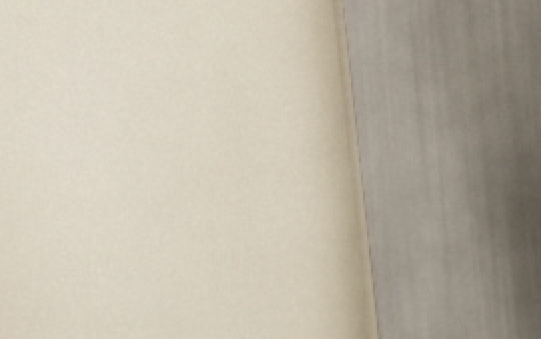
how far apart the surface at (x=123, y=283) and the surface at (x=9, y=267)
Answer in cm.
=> About 1.8 centimeters, straight-line.
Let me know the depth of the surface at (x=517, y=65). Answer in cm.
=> I'd say 20.1 centimeters.
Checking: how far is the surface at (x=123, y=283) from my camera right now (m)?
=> It's roughly 0.209 meters from the lens.
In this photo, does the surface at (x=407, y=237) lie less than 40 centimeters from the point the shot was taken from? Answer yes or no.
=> yes
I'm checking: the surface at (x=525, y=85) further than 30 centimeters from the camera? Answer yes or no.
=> no
